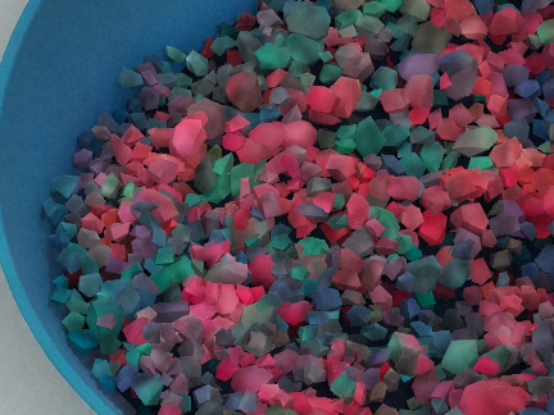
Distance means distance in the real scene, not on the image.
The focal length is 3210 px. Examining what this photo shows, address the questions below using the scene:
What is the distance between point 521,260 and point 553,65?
49 millimetres

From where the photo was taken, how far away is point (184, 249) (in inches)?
26.76

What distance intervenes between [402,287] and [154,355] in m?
0.058

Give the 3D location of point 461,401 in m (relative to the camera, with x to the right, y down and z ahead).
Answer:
(0.038, 0.040, 0.657)

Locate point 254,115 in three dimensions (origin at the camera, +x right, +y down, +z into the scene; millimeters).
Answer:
(-5, -20, 705)

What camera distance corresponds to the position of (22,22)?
0.679 metres

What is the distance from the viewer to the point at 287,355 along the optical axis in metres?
0.663

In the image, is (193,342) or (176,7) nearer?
(193,342)

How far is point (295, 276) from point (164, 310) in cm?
2.9

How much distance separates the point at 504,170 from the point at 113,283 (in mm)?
92

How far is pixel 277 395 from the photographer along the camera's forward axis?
653 millimetres

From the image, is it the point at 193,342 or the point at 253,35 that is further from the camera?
the point at 253,35

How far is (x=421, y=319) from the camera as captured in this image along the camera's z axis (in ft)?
2.227

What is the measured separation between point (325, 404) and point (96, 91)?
0.314ft

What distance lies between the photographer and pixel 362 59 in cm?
70.5

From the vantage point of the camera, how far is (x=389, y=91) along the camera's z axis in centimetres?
70.2

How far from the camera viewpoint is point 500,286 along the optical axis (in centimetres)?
68.2

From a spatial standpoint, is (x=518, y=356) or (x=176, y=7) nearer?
(x=518, y=356)

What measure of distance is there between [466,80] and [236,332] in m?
0.083

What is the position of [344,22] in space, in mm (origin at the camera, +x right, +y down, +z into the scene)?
(15, -41, 711)

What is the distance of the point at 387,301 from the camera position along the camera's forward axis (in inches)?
26.59
